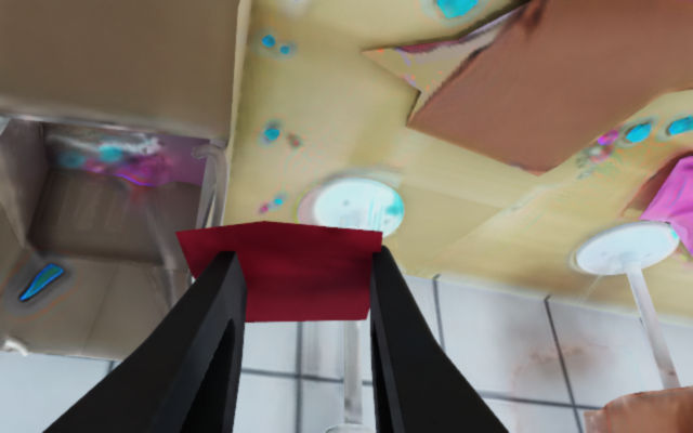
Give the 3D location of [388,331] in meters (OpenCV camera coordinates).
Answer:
(0.006, 0.018, 0.079)

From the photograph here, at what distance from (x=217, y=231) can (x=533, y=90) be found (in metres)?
0.175

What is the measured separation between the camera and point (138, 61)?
11.5cm

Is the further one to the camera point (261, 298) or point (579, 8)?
point (579, 8)

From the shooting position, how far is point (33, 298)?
0.690 ft

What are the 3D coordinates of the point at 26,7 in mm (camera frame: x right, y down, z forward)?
(-72, -47, 116)

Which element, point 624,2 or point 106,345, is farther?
point 106,345

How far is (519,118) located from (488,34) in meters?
0.053

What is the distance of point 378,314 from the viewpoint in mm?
88

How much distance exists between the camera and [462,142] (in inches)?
9.93

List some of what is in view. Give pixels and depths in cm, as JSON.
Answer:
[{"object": "red paper scrap", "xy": [288, 277], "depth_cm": 11.2}]

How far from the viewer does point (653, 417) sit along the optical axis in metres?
0.255

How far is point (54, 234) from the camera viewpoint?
224mm

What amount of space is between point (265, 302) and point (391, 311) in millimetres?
46

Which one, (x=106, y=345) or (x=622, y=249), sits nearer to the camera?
(x=106, y=345)

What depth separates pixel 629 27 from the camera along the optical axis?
0.198 metres

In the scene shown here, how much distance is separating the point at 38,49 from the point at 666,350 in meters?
0.335

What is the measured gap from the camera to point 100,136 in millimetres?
234
